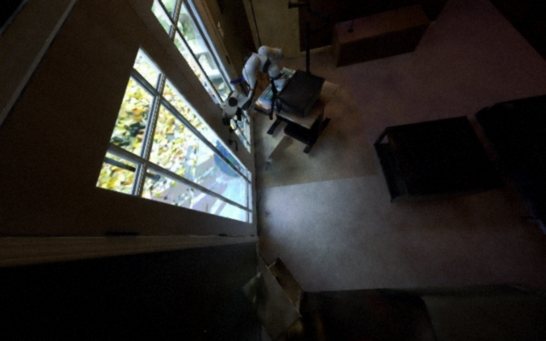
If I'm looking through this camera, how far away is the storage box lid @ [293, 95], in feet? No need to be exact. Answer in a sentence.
The camera's distance to the storage box lid @ [293, 95] comes out to 6 feet.
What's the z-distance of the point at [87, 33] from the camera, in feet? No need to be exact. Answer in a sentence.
The scene depth at the point at [87, 33] is 2 feet.
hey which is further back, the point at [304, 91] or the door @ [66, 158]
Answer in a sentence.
Between the point at [304, 91] and the door @ [66, 158], the more distant from the lens is the point at [304, 91].
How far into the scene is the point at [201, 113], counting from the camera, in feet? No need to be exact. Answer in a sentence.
Looking through the camera, the point at [201, 113] is about 4 feet away.
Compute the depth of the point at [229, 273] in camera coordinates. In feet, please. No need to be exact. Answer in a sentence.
Along the camera's viewing axis, the point at [229, 273] is 4 feet out.
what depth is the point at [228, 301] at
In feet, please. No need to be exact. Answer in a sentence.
The point at [228, 301] appears at a camera distance of 4 feet.
